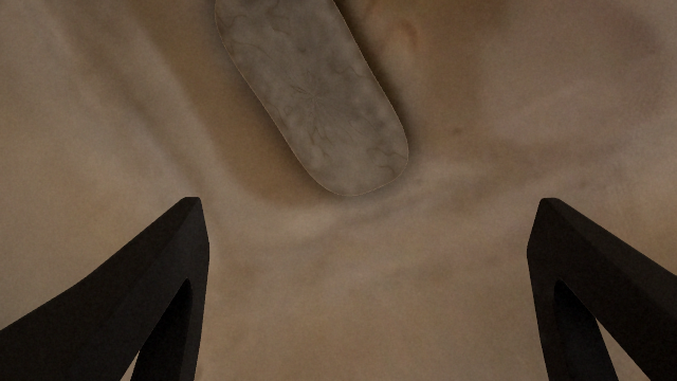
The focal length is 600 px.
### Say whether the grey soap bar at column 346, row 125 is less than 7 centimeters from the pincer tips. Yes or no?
No.

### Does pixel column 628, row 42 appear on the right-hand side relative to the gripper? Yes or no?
Yes.

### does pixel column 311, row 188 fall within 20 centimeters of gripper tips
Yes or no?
Yes.

